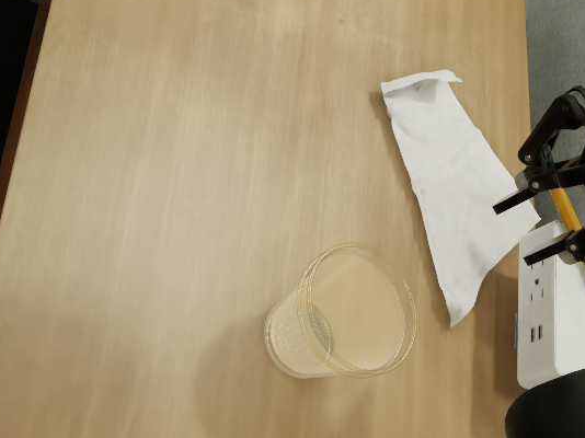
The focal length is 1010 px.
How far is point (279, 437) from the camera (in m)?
0.701
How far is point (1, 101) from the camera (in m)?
1.478
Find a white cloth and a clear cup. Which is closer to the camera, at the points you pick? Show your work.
White cloth: pixel (452, 165), depth ≈ 90.2 cm
Clear cup: pixel (368, 325), depth ≈ 73.3 cm
Compare the depths: 73.3 < 90.2
Answer: clear cup
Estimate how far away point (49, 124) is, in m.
0.676
